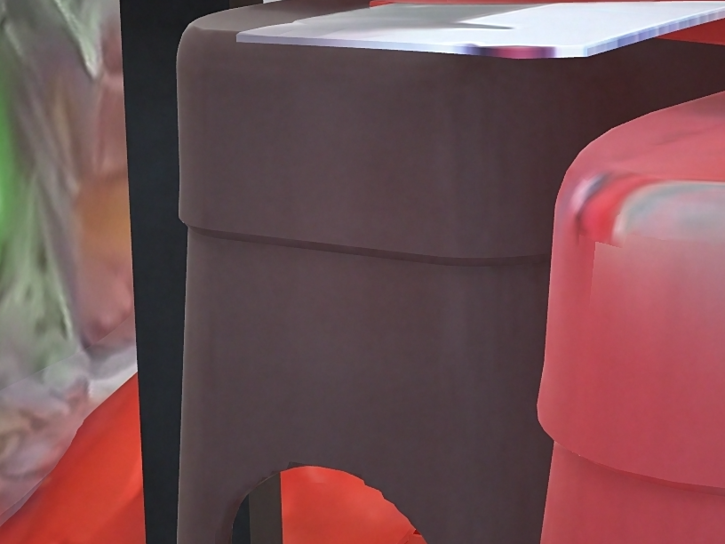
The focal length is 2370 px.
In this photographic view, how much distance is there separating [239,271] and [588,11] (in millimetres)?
151

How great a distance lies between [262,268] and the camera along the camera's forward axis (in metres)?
0.61

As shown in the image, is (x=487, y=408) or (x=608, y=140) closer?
(x=608, y=140)

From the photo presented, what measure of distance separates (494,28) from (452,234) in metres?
0.10

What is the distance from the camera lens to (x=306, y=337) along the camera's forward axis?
609 mm

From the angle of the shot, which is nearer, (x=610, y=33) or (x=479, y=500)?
(x=610, y=33)

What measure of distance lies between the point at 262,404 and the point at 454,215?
0.268 ft

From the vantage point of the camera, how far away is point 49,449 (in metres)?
1.29

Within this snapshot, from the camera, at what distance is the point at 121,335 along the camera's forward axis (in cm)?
137.7

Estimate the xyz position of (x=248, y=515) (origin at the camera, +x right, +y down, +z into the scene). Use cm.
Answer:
(-4.3, 9.1, 89.2)

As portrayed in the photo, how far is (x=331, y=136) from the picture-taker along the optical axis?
1.941 feet

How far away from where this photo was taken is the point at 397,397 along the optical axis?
59.6 cm

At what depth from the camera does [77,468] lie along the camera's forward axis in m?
1.27

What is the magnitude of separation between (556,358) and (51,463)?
2.823 ft

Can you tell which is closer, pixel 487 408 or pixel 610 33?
pixel 610 33

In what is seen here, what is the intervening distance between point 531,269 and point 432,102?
1.90 inches

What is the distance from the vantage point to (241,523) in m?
0.89

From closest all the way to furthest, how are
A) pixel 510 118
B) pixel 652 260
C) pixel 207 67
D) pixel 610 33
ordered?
pixel 652 260 < pixel 610 33 < pixel 510 118 < pixel 207 67

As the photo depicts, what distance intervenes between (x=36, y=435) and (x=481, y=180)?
29.81 inches

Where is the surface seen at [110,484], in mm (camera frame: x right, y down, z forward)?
(-132, 111, 1241)

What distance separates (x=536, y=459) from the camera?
1.930ft

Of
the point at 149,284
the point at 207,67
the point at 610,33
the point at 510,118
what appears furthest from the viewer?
the point at 149,284

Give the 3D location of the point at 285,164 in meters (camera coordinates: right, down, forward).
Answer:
(-0.020, -0.027, 0.602)
